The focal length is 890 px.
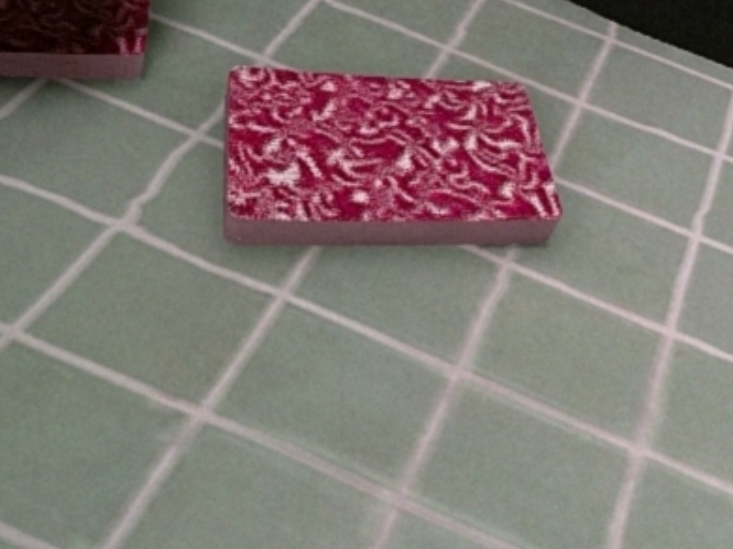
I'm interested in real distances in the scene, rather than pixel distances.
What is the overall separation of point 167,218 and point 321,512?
0.092 metres

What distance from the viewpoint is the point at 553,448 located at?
0.203 meters

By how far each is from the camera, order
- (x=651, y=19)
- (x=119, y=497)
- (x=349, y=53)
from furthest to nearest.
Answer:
(x=651, y=19) > (x=349, y=53) > (x=119, y=497)

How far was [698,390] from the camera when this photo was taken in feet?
0.714

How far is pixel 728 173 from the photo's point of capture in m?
0.270

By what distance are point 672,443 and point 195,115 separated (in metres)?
0.158

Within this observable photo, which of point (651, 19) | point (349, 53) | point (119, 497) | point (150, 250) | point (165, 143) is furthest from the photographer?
point (651, 19)

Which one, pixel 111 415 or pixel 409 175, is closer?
pixel 111 415

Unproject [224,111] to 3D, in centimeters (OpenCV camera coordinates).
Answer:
(-4.0, -4.7, 26.4)

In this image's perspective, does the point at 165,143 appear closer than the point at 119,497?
No

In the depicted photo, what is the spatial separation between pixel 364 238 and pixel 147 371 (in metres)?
0.064

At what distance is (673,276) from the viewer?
24.1 cm

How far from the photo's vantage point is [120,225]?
0.768 ft

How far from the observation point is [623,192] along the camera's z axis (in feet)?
0.852

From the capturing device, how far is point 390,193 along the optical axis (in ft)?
0.777

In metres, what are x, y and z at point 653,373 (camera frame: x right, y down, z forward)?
(0.073, 0.025, 0.220)

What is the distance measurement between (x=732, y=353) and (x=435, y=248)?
83 mm

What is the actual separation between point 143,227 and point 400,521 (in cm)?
10.2

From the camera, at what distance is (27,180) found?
0.241 metres

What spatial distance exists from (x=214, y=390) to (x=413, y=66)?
13.3 centimetres

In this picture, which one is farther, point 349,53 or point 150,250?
point 349,53

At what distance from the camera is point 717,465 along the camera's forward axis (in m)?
0.204

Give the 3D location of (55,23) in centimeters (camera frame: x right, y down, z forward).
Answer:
(-8.8, -7.2, 26.8)
